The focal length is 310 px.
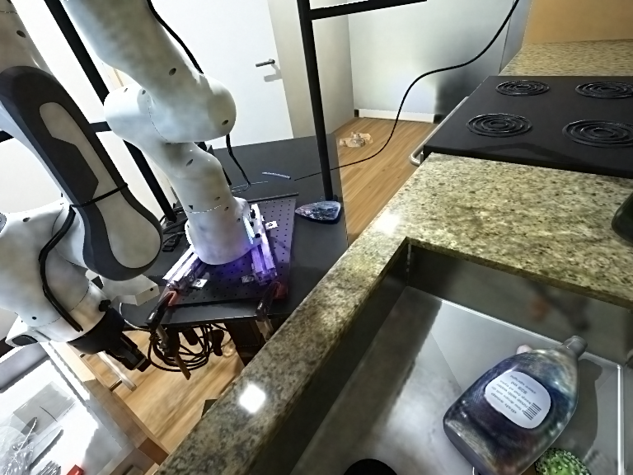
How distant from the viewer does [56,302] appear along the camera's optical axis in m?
0.41

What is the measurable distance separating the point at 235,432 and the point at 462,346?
1.442 feet

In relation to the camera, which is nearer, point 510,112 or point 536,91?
point 510,112

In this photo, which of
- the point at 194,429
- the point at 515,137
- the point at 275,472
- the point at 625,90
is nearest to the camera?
the point at 194,429

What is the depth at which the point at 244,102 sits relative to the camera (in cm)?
203.8

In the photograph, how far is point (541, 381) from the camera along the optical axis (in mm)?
476

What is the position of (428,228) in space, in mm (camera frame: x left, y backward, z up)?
(-231, -653, 18)

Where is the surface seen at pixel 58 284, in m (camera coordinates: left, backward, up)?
(0.335, -0.410, -0.061)

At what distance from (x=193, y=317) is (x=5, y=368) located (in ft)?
1.22

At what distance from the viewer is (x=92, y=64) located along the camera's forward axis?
754 millimetres

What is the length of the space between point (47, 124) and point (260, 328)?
4.448 ft

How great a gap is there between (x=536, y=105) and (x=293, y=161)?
86.1cm

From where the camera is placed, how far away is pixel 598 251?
1.777ft

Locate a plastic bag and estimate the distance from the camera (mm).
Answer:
(48,402), 588 mm

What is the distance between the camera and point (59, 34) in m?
1.47

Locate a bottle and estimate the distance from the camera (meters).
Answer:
(497, 423), 0.447 meters

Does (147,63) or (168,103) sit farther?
(168,103)

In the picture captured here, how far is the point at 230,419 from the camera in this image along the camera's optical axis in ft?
1.35

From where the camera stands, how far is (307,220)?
3.081 feet
